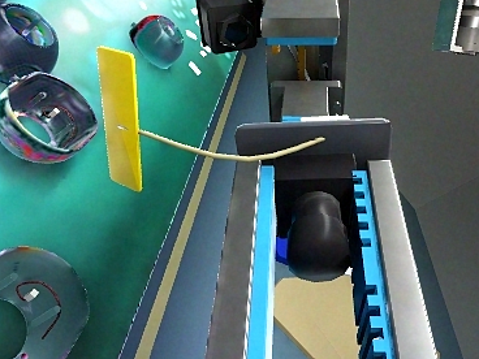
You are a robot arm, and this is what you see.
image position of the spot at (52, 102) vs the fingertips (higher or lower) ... Higher
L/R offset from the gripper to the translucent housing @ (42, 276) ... Left 0.164 m
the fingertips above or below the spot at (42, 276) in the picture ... Above
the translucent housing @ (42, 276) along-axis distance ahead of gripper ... 0.063 m
